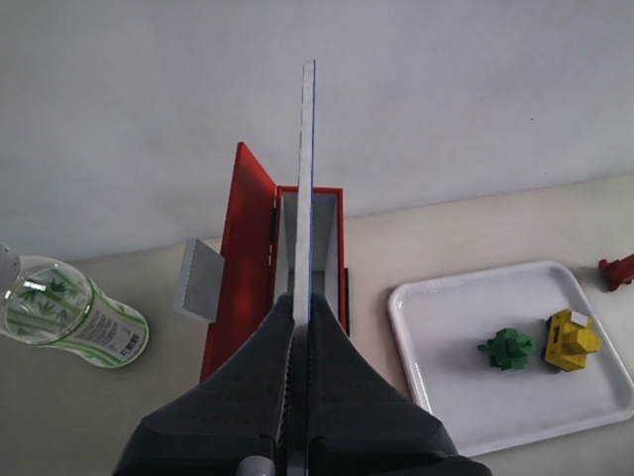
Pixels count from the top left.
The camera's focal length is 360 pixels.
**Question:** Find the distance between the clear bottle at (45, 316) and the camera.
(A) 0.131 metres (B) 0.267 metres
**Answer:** (B)

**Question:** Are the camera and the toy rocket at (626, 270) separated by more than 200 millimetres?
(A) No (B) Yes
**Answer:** (B)

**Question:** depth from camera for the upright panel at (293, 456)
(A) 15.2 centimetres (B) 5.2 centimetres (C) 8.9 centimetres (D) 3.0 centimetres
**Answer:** (C)

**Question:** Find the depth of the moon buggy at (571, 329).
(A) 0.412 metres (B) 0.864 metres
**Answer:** (A)

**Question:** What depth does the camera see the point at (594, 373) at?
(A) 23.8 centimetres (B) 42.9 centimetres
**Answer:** (B)

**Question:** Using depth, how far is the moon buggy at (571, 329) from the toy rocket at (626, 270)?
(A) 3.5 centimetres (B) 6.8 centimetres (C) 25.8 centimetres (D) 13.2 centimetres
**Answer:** (D)

